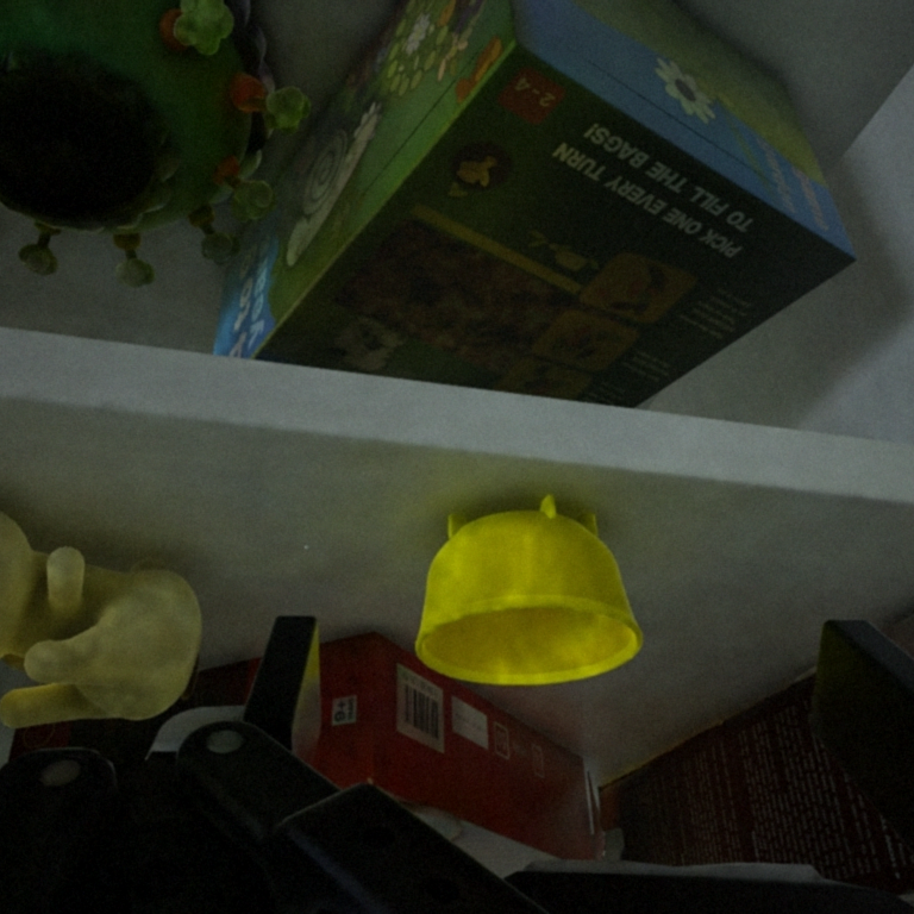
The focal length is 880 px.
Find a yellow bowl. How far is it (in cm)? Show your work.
Location: (500, 594)
Endpoints: (422, 614), (620, 576)
Apparent span = √((620 - 422)² + (614 - 576)²) = 202 px
Actual span ≈ 5.2 cm
Depth = focal length · actual span / apparent span = 880 · 5.2 / 202 = 22.7 cm
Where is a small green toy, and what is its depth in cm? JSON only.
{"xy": [42, 256], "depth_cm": 48.0}
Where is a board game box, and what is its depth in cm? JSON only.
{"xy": [617, 32], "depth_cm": 35.4}
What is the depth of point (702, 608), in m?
0.300
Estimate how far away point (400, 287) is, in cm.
39.8
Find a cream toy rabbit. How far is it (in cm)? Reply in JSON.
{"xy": [100, 658], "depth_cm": 22.8}
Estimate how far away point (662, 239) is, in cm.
37.2
